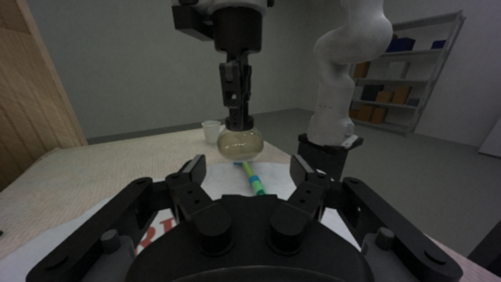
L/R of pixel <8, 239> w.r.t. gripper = Left
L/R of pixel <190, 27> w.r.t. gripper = Left
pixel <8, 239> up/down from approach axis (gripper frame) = 170 millimetres down
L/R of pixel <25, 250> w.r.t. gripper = Left
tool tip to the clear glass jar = 120 millimetres
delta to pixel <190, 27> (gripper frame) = 75 millimetres left, then 149 millimetres up, then 104 millimetres forward
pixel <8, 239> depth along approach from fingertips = 70 millimetres
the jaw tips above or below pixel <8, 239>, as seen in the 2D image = Above
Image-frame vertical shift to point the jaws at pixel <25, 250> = Down
